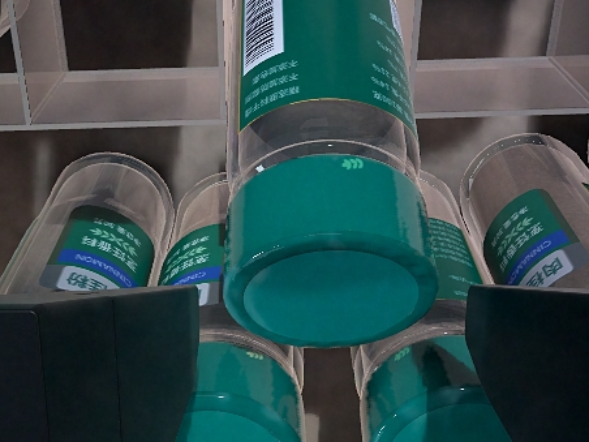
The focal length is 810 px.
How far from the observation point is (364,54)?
17.0 centimetres

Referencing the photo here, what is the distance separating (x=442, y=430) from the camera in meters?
0.172

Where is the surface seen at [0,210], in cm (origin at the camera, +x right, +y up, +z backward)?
(-10.1, 0.4, -27.7)

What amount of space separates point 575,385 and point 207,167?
18.2 cm

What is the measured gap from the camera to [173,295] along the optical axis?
0.118 meters

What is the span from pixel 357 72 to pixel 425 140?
10.6 centimetres

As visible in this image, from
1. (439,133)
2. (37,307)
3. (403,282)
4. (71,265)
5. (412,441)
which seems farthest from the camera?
(439,133)

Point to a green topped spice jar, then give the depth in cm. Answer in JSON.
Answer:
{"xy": [329, 106], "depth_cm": 15.9}

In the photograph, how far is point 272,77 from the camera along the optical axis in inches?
6.58

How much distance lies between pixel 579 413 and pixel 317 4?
10.7 centimetres

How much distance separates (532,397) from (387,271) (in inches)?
1.58

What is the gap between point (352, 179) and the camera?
14.8cm

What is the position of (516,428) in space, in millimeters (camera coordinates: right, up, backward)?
(33, -31, -122)

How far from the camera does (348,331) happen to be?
16.7 centimetres

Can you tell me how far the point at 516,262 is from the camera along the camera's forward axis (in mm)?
213

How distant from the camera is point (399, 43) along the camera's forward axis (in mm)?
185

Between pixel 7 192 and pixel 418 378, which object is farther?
pixel 7 192

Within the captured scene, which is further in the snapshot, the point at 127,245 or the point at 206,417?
the point at 127,245
